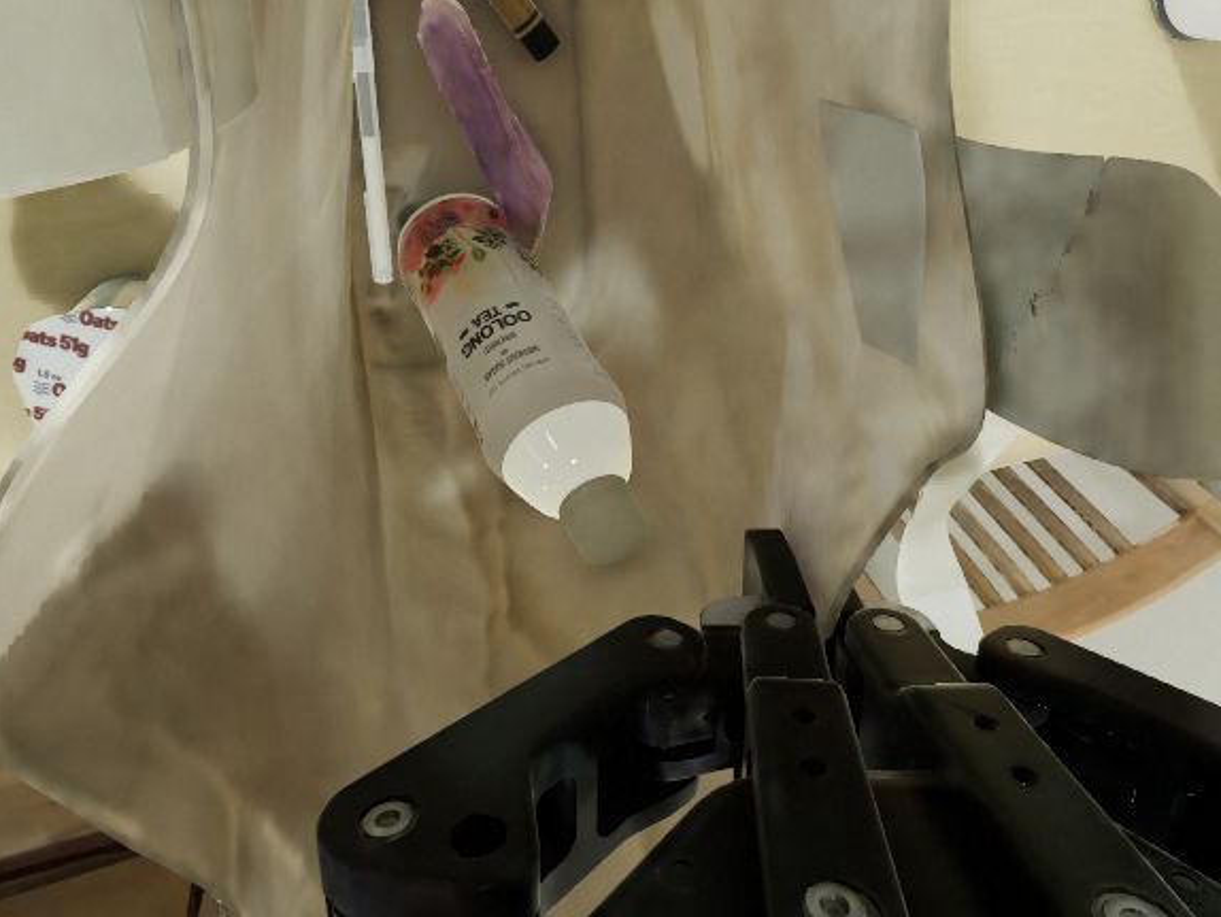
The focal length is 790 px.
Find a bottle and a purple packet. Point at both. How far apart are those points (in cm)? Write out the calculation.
Bottle: at (462, 279), depth: about 36.9 cm
Purple packet: at (526, 205), depth: about 38.7 cm
Difference across the image: about 4.9 cm
Depth difference = 38.7 - 36.9 = 1.8 cm
Straight-line distance = sqrt(difference across the image^2 + depth difference^2) = sqrt(4.9^2 + 1.8^2) = 5.2 cm
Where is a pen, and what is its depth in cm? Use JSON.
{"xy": [369, 126], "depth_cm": 38.5}
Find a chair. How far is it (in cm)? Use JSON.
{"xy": [1198, 549], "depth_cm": 94.7}
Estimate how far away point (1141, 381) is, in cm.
8.1
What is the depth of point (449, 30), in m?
0.338
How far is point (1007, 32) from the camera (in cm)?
61.5
